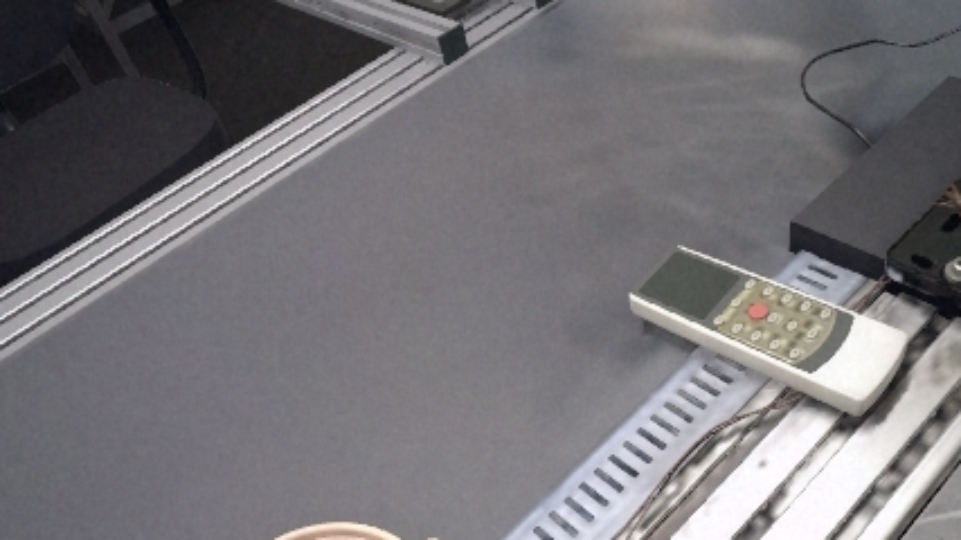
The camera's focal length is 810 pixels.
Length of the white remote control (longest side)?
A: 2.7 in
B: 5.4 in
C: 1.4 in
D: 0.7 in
B
